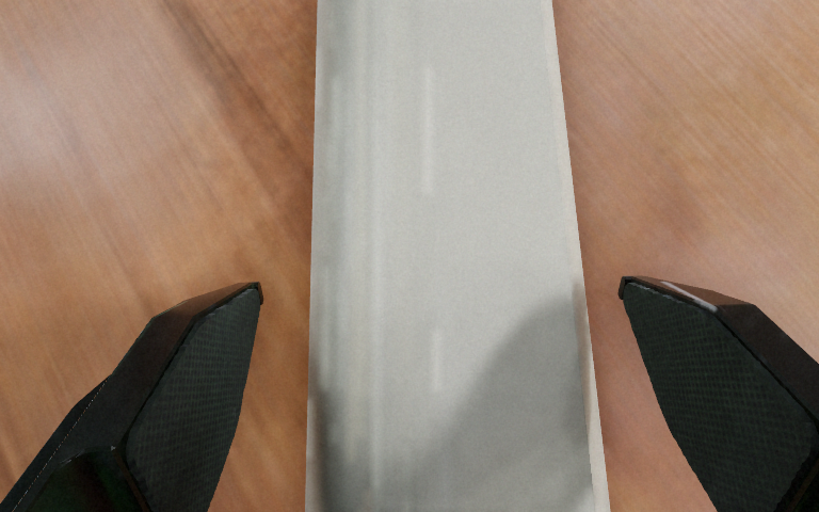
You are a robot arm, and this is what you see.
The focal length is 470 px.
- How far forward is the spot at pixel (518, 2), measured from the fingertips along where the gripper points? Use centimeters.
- Roughly 4.0 centimeters
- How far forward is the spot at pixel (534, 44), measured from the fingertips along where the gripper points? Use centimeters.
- Roughly 3.4 centimeters
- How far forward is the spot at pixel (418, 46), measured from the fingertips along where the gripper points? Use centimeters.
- Roughly 2.0 centimeters
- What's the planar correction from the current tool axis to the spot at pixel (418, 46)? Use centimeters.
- Left 0.6 centimeters, up 5.0 centimeters
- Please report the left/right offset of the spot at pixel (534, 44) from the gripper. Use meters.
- Right 0.023 meters
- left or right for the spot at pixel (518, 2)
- Right
